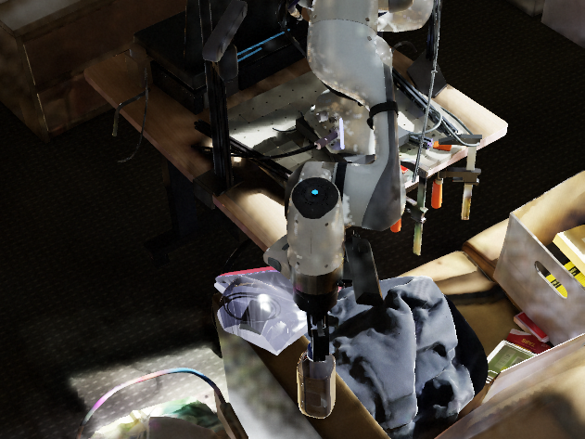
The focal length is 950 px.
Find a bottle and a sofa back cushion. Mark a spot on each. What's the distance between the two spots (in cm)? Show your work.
Bottle: at (309, 374), depth ≈ 168.5 cm
Sofa back cushion: at (548, 419), depth ≈ 156.5 cm
Difference across the image ≈ 38.8 cm
Depth difference = 168.5 - 156.5 = 12.0 cm
Straight-line distance = sqrt(difference across the image^2 + depth difference^2) = sqrt(38.8^2 + 12.0^2) = 40.6 cm
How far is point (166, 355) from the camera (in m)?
2.825
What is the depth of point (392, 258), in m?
3.018
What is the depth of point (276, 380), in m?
1.867
